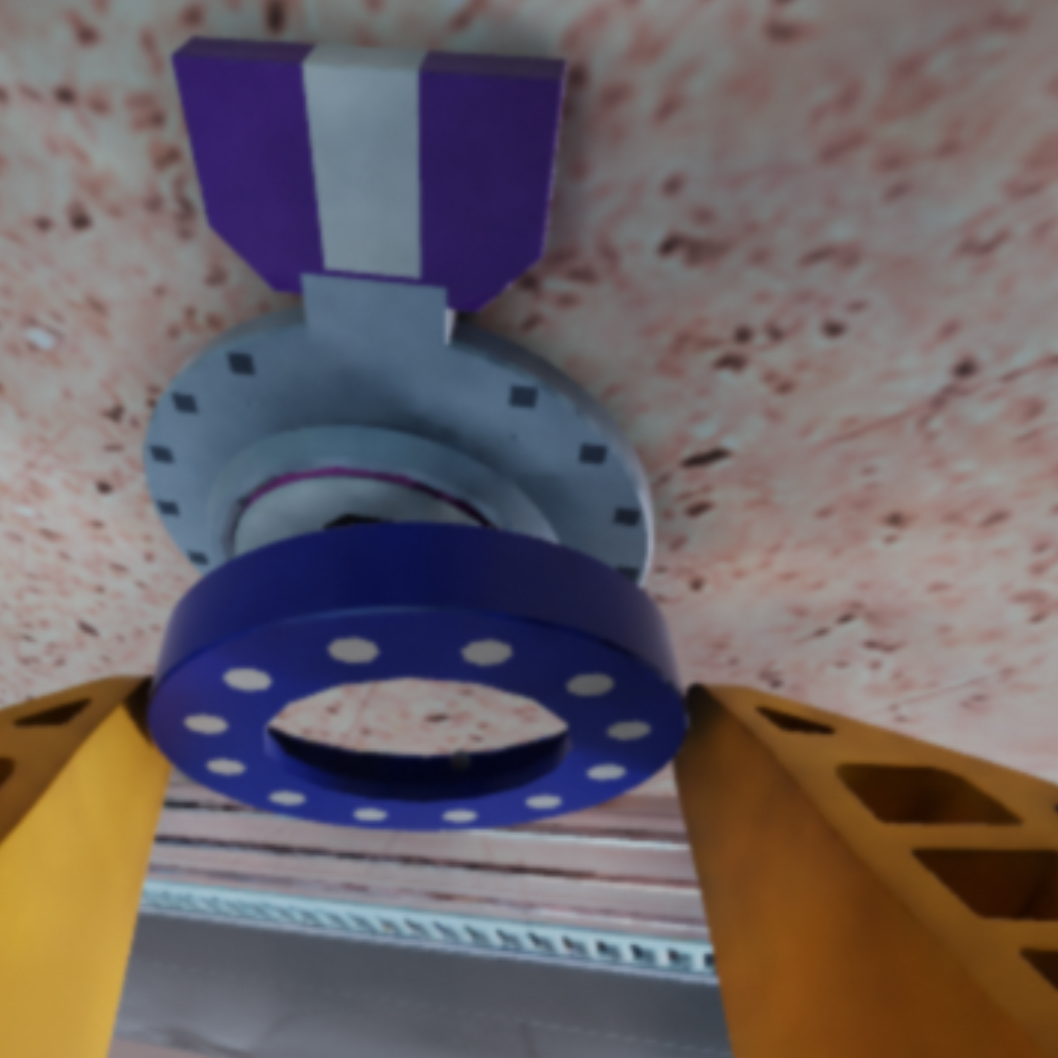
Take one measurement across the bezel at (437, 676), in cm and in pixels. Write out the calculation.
Real size: about 5.2 cm
Edge pixels: (155, 676), (679, 676)
Size in pixels = 679 - 155 = 524 px
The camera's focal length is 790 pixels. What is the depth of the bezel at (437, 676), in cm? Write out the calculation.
Distance = focal length * real size / size in pixels = 790 * 5.2 / 524 = 7.8 cm
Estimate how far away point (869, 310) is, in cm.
7.9
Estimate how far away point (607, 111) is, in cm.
7.0
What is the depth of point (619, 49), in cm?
6.6
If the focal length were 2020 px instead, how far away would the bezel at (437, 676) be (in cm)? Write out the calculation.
Distance = focal length * real size / size in pixels = 2020 * 5.2 / 524 = 20.0 cm
